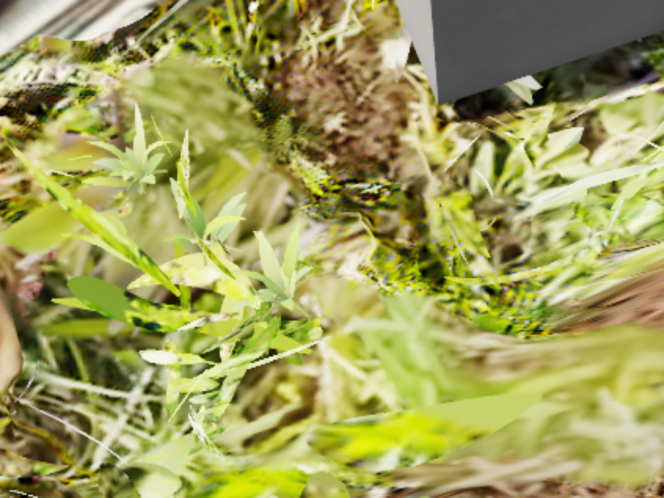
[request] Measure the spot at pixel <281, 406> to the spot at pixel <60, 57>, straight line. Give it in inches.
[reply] About 7.2in apart.
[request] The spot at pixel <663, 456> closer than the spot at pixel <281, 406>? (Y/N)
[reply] Y
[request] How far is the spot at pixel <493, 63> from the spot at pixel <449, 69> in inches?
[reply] Roughly 0.8in in a straight line.
